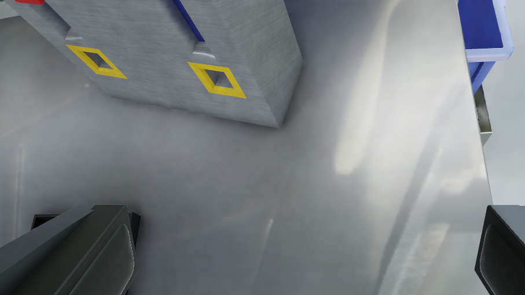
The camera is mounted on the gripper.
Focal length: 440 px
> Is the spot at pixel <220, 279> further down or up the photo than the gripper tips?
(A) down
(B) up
A
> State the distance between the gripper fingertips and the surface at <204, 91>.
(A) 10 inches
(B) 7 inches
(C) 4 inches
A
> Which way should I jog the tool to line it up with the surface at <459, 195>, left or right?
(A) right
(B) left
A
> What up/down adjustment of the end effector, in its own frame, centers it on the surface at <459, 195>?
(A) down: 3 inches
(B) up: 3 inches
A
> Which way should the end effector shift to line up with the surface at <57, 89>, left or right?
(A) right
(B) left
B
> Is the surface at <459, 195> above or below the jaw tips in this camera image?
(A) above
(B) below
A
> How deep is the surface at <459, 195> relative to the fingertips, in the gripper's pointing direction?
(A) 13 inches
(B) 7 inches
B
